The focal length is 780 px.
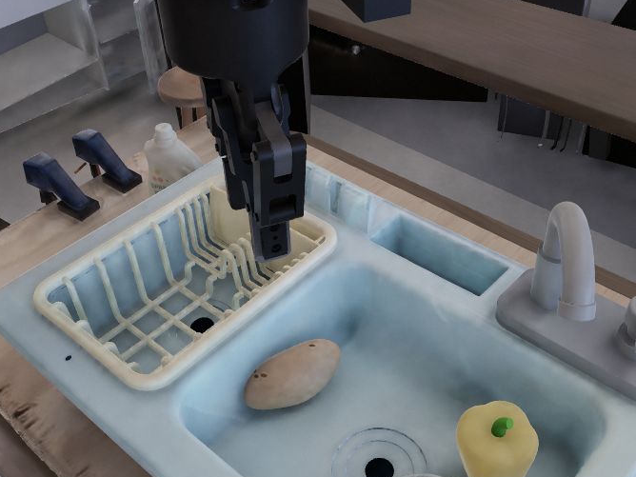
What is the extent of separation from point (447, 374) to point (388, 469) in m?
0.074

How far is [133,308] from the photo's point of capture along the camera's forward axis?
59.1 cm

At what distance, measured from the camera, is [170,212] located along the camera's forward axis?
0.587 metres

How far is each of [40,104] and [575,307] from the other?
2.075m

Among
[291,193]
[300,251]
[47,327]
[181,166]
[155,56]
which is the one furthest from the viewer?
[155,56]

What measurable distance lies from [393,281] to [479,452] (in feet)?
0.463

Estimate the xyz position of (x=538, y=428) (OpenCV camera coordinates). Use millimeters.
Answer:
(139, 120, 490)

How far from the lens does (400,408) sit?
0.513 m

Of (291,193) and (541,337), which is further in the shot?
(541,337)

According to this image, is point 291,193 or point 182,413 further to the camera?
point 182,413

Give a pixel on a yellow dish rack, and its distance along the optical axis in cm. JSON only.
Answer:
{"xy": [227, 223], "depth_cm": 60.7}

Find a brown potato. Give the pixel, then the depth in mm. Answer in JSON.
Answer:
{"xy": [310, 364], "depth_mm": 507}

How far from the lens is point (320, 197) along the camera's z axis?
1.918 feet

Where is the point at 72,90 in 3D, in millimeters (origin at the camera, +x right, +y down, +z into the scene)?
(-713, -429, 2266)

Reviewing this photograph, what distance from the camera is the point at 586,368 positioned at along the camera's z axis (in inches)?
17.90

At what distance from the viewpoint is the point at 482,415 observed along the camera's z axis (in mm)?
441

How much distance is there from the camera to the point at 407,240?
58.6 centimetres

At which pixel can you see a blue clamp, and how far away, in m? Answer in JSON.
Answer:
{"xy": [38, 165], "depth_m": 0.717}

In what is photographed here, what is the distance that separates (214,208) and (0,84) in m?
1.790

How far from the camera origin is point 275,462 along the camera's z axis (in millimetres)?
488

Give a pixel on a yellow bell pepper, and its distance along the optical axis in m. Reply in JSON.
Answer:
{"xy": [494, 428], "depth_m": 0.432}
